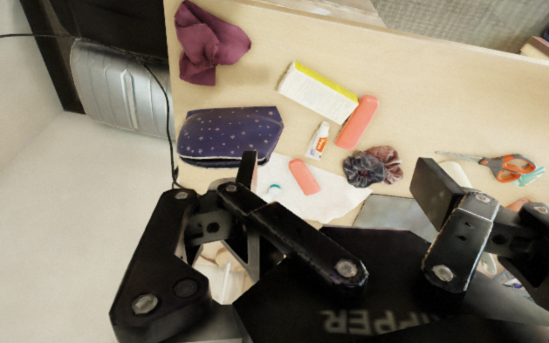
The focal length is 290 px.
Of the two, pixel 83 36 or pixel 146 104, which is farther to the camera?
pixel 146 104

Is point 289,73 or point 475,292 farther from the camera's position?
point 289,73

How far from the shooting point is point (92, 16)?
959 millimetres

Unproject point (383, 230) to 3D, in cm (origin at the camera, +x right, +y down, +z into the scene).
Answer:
(3.8, 2.1, 10.1)

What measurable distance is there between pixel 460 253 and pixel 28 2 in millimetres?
1552

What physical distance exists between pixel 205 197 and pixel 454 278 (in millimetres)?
89

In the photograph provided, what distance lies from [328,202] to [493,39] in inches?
41.27

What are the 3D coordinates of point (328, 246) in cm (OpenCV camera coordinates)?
(1.5, 2.1, 8.3)

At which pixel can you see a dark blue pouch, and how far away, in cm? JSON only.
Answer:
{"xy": [254, 127], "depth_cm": 50.4}

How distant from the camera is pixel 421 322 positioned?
0.229 feet

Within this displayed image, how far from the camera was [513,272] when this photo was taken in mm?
115

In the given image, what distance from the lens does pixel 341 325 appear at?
6.9 centimetres

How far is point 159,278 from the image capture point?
0.076 meters

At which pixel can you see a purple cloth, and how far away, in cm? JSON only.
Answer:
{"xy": [229, 43], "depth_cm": 46.5}

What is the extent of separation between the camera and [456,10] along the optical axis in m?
1.101

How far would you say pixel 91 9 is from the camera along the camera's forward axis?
94.4 centimetres

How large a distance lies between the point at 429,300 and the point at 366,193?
654 millimetres

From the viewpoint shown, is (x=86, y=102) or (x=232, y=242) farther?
(x=86, y=102)

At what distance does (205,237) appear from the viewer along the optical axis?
0.383ft

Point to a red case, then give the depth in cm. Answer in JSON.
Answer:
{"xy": [298, 174], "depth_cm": 64.6}
